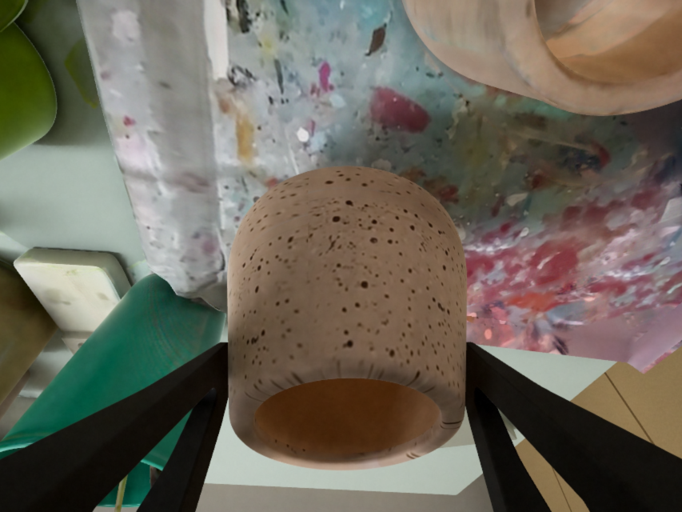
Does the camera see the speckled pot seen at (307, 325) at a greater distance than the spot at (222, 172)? no
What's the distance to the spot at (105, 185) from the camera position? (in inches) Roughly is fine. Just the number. 8
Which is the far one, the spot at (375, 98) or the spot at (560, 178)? spot at (560, 178)
